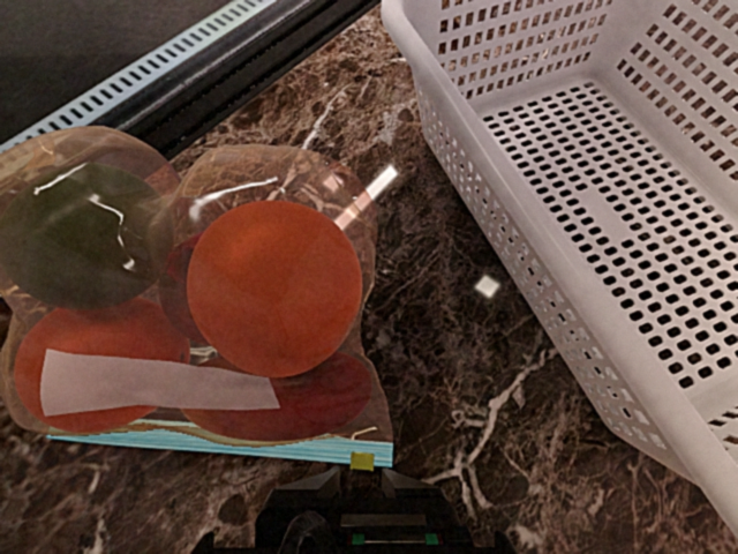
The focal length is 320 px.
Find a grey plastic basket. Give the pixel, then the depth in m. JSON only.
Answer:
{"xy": [491, 169], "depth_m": 0.144}

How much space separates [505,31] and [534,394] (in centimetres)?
27.1

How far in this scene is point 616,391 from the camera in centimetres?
15.5

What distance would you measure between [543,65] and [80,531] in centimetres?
47.7

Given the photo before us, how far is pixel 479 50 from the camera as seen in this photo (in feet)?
0.818

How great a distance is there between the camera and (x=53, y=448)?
19.8cm

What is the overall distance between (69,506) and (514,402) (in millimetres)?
279

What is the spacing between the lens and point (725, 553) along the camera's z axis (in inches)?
6.96

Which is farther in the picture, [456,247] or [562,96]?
[562,96]

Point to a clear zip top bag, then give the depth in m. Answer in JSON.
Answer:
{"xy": [168, 345], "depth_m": 0.132}

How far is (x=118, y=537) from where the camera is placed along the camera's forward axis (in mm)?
181

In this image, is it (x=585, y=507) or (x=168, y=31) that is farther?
(x=168, y=31)

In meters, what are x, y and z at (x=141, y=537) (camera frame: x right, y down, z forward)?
(-0.131, 0.150, 0.181)

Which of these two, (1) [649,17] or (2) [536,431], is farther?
(1) [649,17]

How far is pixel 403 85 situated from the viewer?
31.4 centimetres

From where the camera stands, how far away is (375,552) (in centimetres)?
9.3

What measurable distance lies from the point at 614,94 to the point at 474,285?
0.243m

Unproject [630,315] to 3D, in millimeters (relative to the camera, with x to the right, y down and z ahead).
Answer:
(188, 28, 227)

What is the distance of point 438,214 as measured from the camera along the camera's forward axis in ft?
0.851
